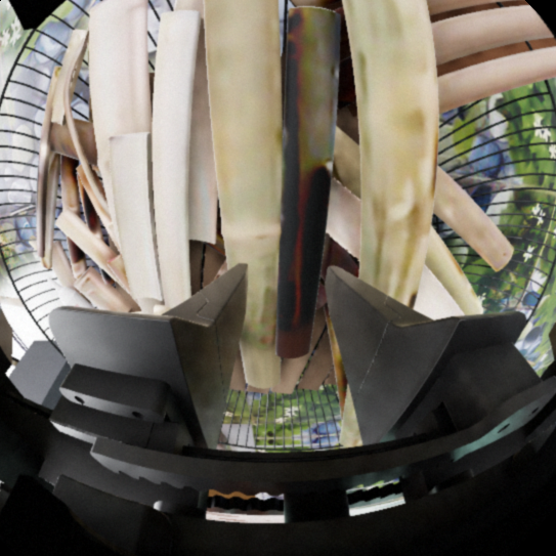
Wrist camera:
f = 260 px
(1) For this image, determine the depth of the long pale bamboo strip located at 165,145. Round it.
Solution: About 11 centimeters.
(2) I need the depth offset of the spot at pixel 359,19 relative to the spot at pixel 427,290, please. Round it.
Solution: About -10 centimeters.
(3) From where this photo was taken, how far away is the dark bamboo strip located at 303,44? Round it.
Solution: About 8 centimeters.
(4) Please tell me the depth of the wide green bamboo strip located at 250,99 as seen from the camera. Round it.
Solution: About 9 centimeters.
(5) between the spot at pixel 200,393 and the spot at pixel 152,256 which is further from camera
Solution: The spot at pixel 152,256.
